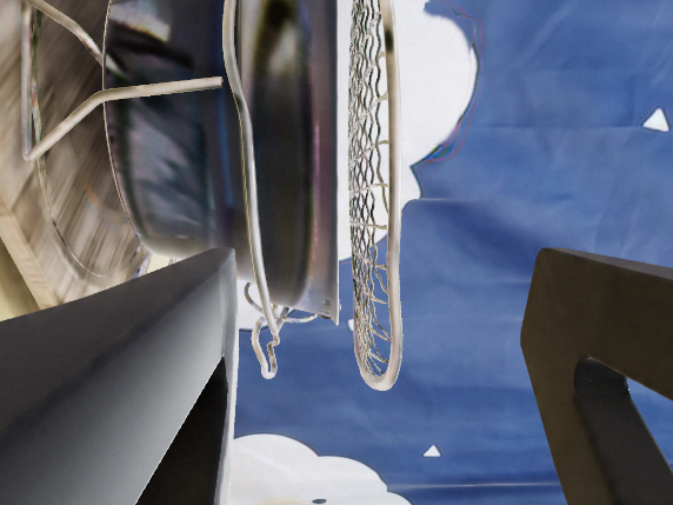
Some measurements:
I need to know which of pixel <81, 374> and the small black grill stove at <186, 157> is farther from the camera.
small black grill stove at <186, 157>

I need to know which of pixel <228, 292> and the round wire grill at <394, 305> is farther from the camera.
round wire grill at <394, 305>

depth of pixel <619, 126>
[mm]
551

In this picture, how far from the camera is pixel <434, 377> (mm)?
714

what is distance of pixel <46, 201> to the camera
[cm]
27.0

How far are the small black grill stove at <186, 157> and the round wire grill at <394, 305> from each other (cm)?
10.6

